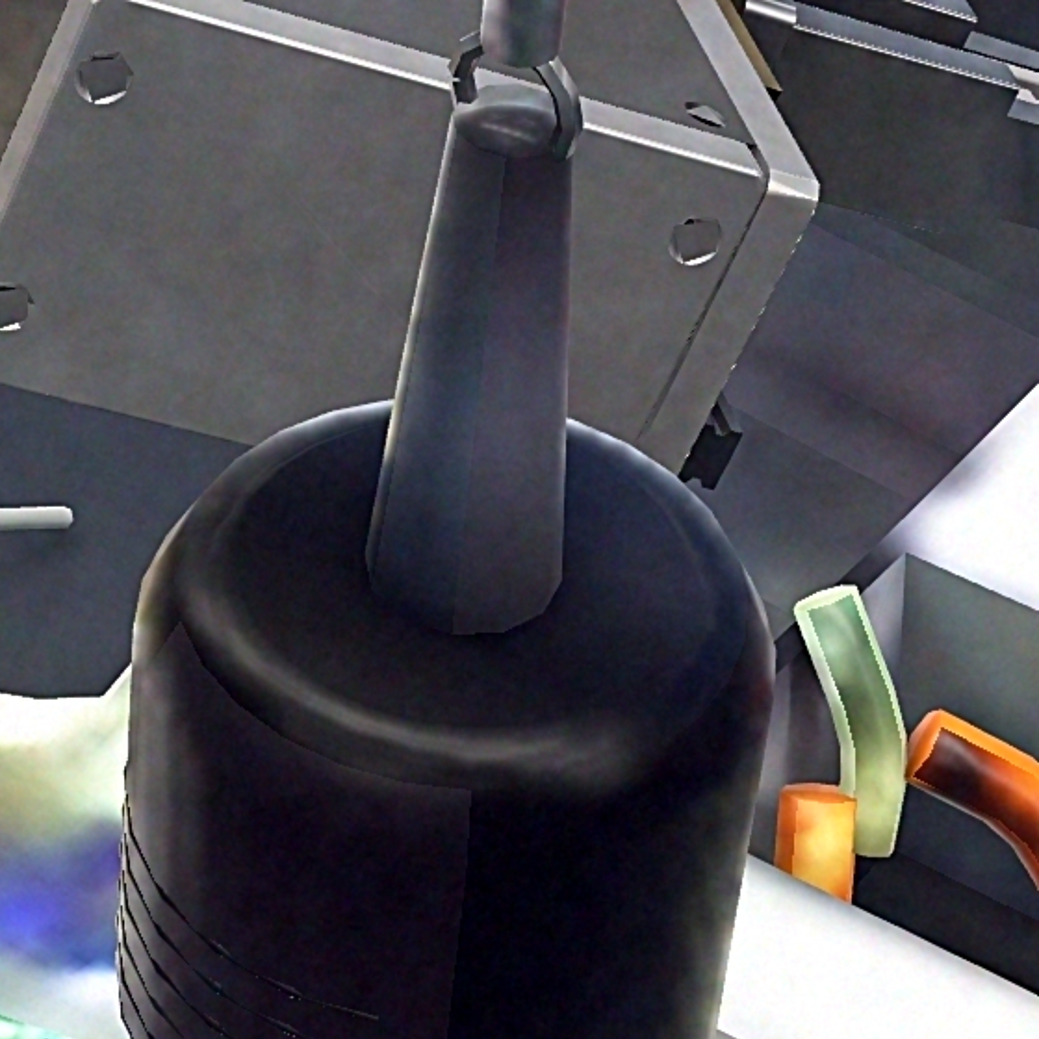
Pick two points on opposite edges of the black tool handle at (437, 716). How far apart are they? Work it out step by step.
Physical size ≈ 5.1 cm
Opposite edges: (130, 701), (768, 733)
Size in the image = √((768 − 130)² + (733 − 701)²) = 639 px
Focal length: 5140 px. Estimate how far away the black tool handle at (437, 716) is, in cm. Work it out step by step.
Depth = focal length × physical size / size in the image = 5140 × 5.1 / 639 = 41.0 cm
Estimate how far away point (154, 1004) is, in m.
0.429
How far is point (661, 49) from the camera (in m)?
0.511
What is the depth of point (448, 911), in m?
0.401
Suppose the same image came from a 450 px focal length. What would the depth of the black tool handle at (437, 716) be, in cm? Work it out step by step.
Depth = focal length × physical size / size in the image = 450 × 5.1 / 639 = 3.6 cm
